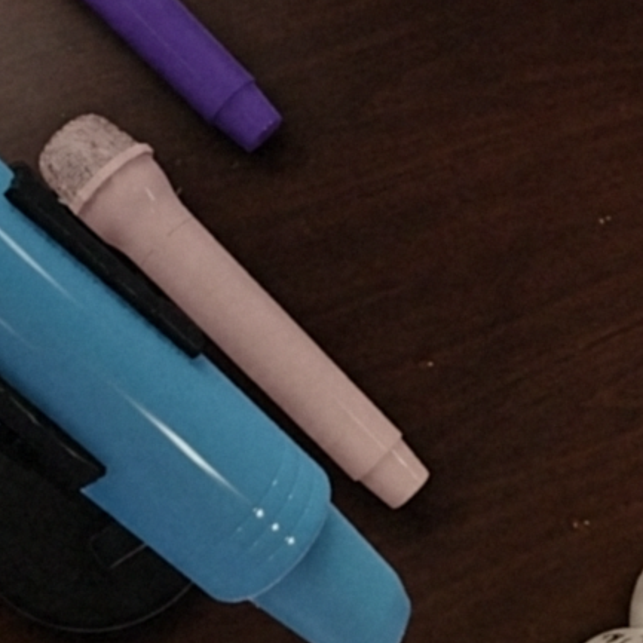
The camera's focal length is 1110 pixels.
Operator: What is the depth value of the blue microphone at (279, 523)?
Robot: approximately 7.9 inches
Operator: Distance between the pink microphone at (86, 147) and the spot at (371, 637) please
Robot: approximately 13.6 inches
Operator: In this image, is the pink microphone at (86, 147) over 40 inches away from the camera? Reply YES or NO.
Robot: NO
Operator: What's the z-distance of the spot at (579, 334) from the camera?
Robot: approximately 22.8 inches
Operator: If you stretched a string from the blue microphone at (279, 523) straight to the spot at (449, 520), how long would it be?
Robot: approximately 14.0 inches
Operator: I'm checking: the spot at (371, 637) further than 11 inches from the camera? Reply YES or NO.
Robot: NO
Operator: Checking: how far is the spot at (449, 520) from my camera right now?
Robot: approximately 21.4 inches
